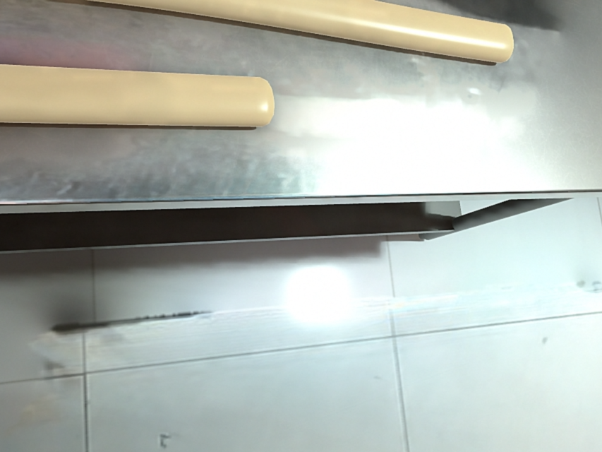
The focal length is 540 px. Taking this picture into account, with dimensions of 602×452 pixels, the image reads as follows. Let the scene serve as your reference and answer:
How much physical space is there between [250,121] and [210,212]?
2.074ft

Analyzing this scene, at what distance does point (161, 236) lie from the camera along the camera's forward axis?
3.814 ft

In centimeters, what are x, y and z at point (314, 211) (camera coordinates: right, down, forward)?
(3.2, -3.5, 128.6)

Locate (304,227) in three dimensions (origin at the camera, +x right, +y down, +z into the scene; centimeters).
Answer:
(0.8, 0.2, 127.1)

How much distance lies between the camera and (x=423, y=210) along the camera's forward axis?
4.539 ft

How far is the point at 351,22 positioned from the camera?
0.653 meters

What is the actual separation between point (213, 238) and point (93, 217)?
0.252 meters

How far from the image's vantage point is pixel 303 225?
4.169ft

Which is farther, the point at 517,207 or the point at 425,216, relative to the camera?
the point at 425,216

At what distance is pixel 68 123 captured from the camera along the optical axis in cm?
54.7

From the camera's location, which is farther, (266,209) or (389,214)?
(389,214)

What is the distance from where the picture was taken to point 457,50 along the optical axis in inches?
27.85

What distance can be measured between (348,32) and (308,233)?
2.181ft

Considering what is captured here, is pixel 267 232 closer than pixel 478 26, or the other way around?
pixel 478 26

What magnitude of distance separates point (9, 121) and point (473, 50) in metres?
0.562

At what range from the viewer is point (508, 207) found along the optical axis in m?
1.199

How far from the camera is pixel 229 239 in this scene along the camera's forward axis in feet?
3.967
